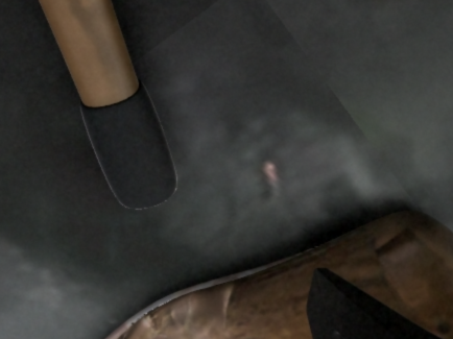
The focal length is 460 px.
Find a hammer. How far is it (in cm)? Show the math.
Position in the image: (118, 92)
Endpoints: (61, 52), (121, 30)
Size in the image = sqrt((121 - 61)^2 + (52 - 30)^2) = 64 px
Actual size ≈ 2.6 cm
Depth = focal length * actual size / size in the image = 460 * 2.6 / 64 = 18.7 cm
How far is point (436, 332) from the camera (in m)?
0.227
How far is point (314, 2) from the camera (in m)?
0.202
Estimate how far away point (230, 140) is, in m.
0.240
